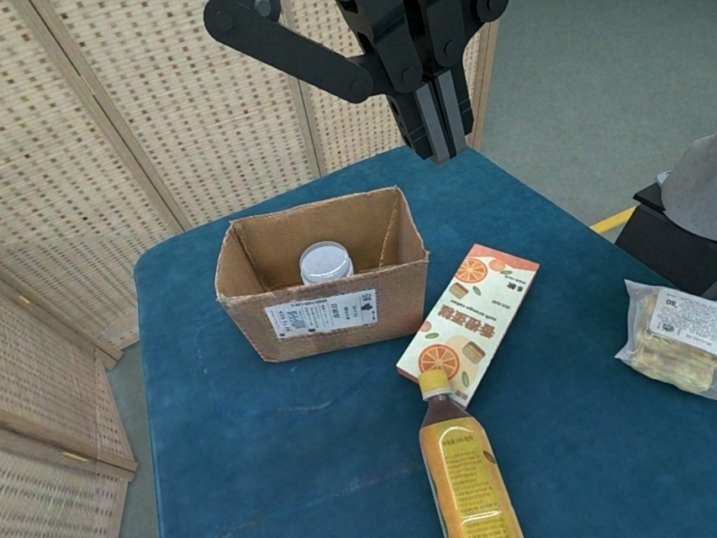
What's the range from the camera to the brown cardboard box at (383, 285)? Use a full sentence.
In camera coordinates, the brown cardboard box at (383, 285) has a depth of 40.8 cm.
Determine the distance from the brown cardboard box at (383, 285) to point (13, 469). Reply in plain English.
Straight-line distance, the brown cardboard box at (383, 285) to point (13, 469): 93.8 cm.
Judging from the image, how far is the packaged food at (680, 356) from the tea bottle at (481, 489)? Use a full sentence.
The estimated distance from the tea bottle at (481, 489) to the packaged food at (680, 356) is 26.8 cm.
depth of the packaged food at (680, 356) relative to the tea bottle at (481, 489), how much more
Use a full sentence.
The distance from the camera to the packaged food at (680, 356) exceeds that to the tea bottle at (481, 489) by 8.9 cm.
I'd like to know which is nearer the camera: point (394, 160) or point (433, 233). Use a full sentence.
When point (394, 160) and point (433, 233) are compared by distance to the camera, the closer is point (433, 233).
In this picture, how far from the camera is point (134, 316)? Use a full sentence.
The distance from the camera to point (134, 316) is 130.2 cm.
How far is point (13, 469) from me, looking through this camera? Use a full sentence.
The depth of point (13, 469) is 73.7 cm.
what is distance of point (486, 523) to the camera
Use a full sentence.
In this image, the depth of point (486, 523) is roughly 30.8 cm.
